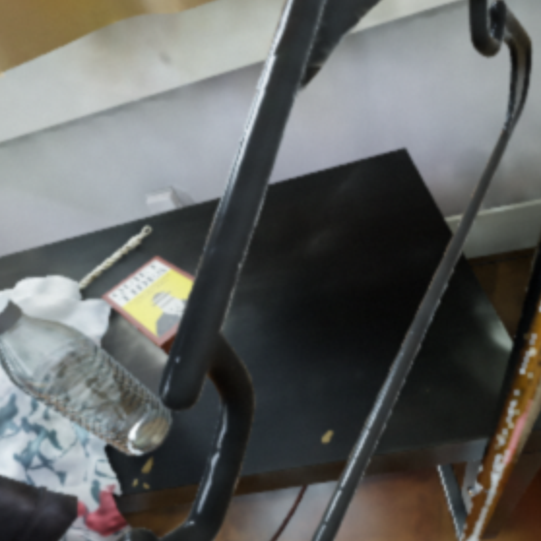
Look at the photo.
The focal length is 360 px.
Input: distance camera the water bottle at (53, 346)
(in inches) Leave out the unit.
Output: 11.4
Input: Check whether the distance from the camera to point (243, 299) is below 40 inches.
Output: yes
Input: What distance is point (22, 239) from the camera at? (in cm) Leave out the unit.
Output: 118.3
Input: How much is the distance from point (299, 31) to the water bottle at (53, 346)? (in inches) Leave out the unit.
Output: 11.5
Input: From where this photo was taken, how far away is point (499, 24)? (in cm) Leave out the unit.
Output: 16.9
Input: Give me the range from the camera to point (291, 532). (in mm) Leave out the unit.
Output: 645
